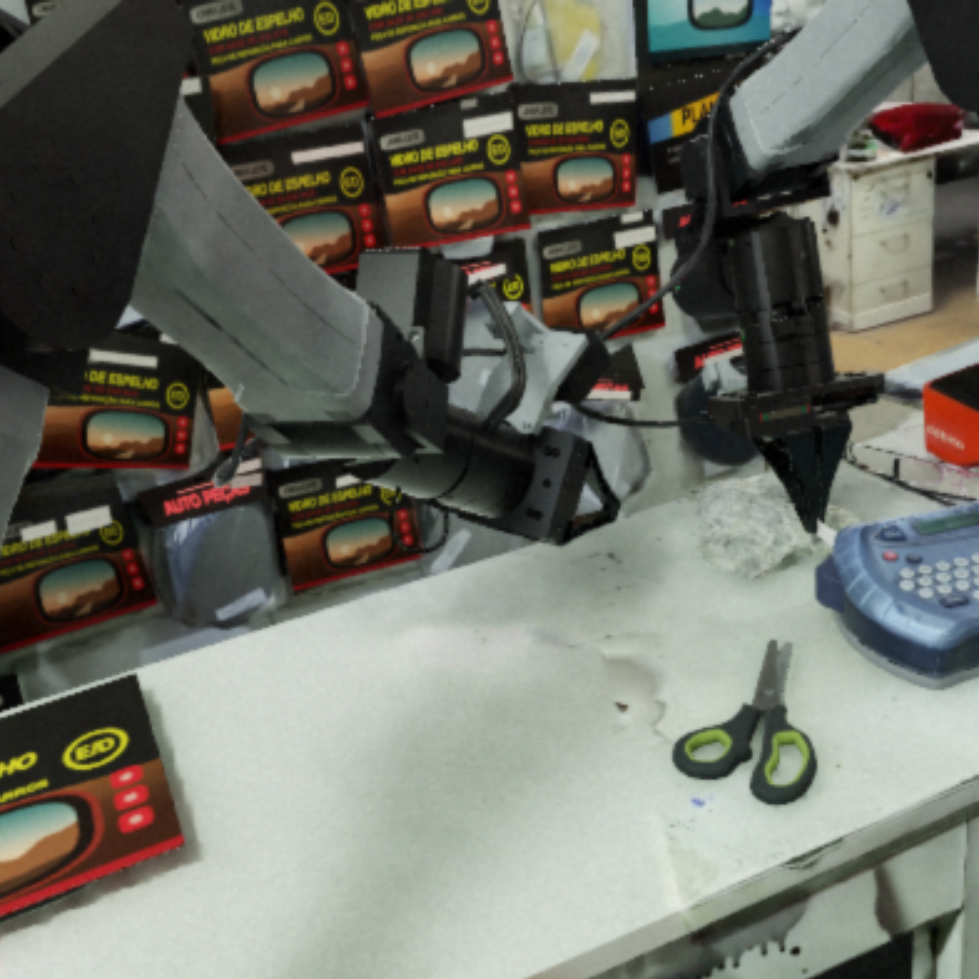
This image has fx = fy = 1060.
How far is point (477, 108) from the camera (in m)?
1.55
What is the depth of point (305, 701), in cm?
67.9
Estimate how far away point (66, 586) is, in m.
1.54
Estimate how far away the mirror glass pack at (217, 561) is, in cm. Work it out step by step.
Actual size ~ 23.9 cm
Opposite edges: (199, 473), (230, 617)
Size in the image = sqrt((230 - 199)**2 + (617 - 473)**2) = 147 px
Distance from the camera = focal length * actual size / size in the image = 1060 * 23.9 / 147 = 172.3 cm
